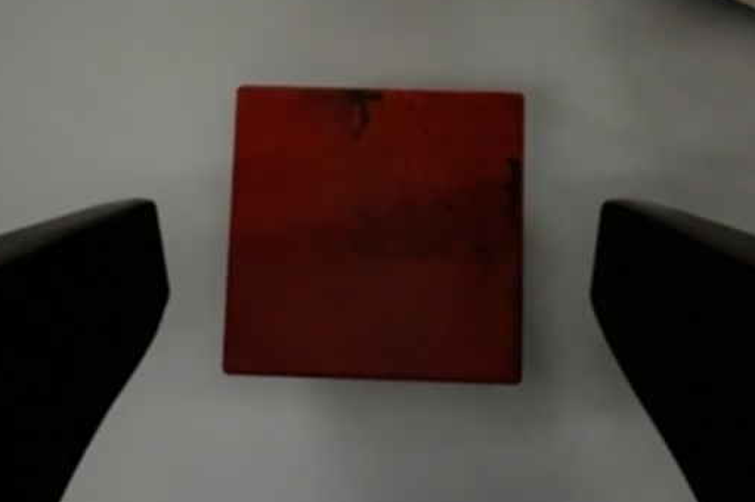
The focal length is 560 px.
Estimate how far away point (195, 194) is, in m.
0.143
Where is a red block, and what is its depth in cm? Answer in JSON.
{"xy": [349, 174], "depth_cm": 9.4}
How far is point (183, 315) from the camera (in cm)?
14.1
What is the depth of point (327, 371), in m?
0.091
